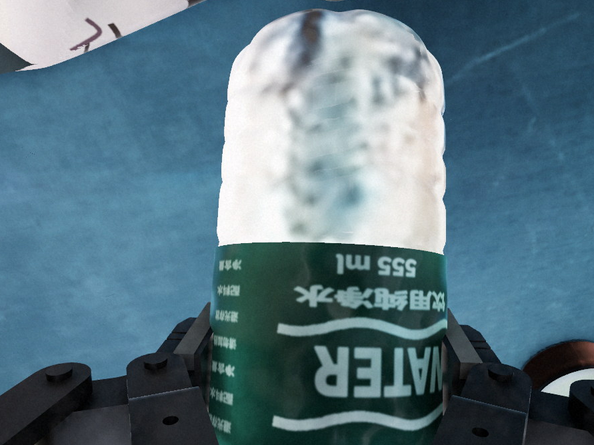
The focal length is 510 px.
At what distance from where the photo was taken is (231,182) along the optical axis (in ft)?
0.432

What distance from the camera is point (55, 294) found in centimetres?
31.6

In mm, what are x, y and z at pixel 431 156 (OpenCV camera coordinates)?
(34, -17, 128)

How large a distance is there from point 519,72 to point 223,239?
18.8cm

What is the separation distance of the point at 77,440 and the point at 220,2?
7.21 inches

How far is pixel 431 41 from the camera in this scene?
0.235m

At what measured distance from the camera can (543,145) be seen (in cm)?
27.2

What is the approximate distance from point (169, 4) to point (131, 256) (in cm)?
15.9

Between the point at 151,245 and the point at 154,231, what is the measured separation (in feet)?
0.035

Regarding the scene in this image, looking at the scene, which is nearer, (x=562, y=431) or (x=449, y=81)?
(x=562, y=431)

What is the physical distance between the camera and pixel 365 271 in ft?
0.373

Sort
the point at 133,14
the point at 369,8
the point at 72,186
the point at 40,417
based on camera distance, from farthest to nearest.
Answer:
the point at 72,186
the point at 369,8
the point at 133,14
the point at 40,417

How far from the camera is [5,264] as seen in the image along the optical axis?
0.300 metres

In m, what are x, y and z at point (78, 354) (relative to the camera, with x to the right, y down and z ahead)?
(-0.148, 0.089, 0.349)

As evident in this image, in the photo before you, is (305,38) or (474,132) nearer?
(305,38)

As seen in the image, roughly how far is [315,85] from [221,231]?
45mm

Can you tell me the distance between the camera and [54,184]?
0.888 ft

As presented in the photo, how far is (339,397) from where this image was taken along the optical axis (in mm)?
109

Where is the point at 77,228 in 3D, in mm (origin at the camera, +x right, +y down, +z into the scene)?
(-124, 3, 288)

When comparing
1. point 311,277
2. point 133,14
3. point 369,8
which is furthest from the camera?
point 369,8

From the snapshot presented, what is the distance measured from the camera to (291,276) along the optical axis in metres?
0.115

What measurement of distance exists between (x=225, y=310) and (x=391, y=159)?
54mm

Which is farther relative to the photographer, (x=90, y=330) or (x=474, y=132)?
(x=90, y=330)
